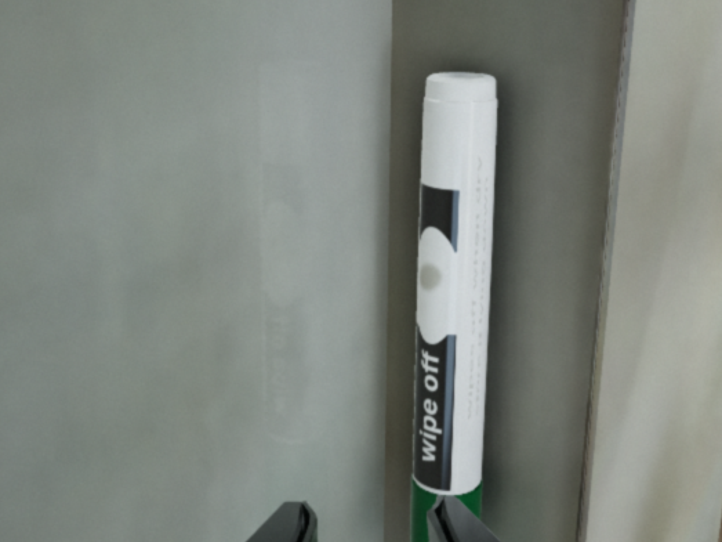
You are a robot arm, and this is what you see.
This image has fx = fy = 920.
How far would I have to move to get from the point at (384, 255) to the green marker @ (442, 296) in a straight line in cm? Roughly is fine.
Straight line: 3 centimetres.
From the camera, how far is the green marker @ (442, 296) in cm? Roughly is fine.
21 centimetres or so.
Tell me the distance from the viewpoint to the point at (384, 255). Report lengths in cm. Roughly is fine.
The camera is 23 centimetres from the point at (384, 255).
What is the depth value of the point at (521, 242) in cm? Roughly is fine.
About 21 centimetres.
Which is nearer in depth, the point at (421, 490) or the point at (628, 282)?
Closer: the point at (421, 490)
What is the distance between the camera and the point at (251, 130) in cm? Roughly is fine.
I'd estimate 18 centimetres.
